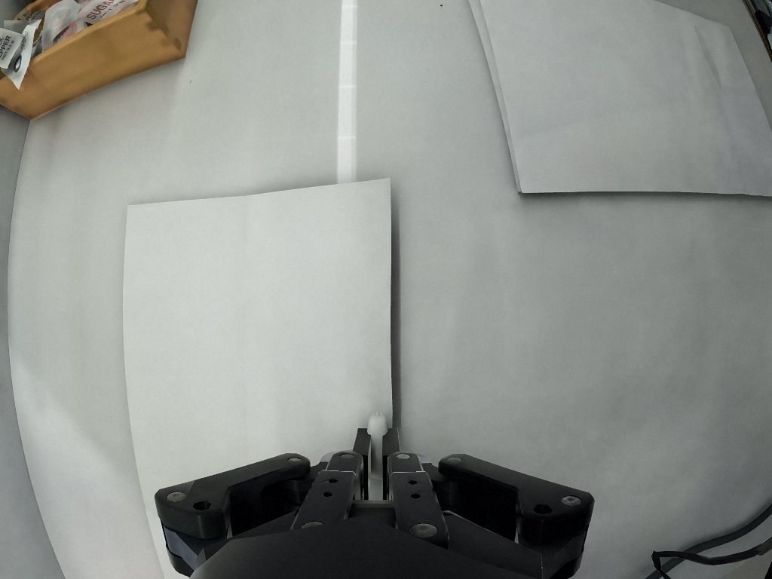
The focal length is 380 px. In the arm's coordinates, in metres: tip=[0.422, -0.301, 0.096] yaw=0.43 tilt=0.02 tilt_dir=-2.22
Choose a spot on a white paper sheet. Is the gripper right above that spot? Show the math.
White paper sheet: pixel (587, 81)
Spot straight below the gripper: (379, 429)
Gap right in the image: about 0.140 m
Gap up in the image: about 0.216 m
Image right, in the arm's axes = (cos(yaw), sin(yaw)) = (cos(0.43), sin(0.43)) = (0.909, 0.417)
Image up, in the arm's axes = (-sin(yaw), cos(yaw)) = (-0.417, 0.909)
Move = gap right * image right + gap up * image up = 0.140 * (0.909, 0.417) + 0.216 * (-0.417, 0.909) = (0.037, 0.255) m
Goal = tip + move = (0.422, -0.301) + (0.037, 0.255) = (0.459, -0.046) m
Length of the move = sqrt(0.037^2 + 0.255^2) = 0.258 m
Lined up (within 0.02 m)? 0.258 >= 0.02, so no
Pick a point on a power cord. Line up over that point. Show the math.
Power cord: pixel (715, 543)
Spot straight below the gripper: (379, 429)
Gap right in the image: about 0.283 m
Gap up in the image: about -0.139 m
Image right, in the arm's axes = (cos(yaw), sin(yaw)) = (cos(0.43), sin(0.43)) = (0.909, 0.417)
Image up, in the arm's axes = (-sin(yaw), cos(yaw)) = (-0.417, 0.909)
Move = gap right * image right + gap up * image up = 0.283 * (0.909, 0.417) + (-0.139) * (-0.417, 0.909) = (0.315, -0.008) m
Goal = tip + move = (0.422, -0.301) + (0.315, -0.008) = (0.737, -0.309) m
Length of the move = sqrt(0.315^2 + (-0.008)^2) = 0.315 m
Already lined up (within 0.02 m)? 0.315 >= 0.02, so no
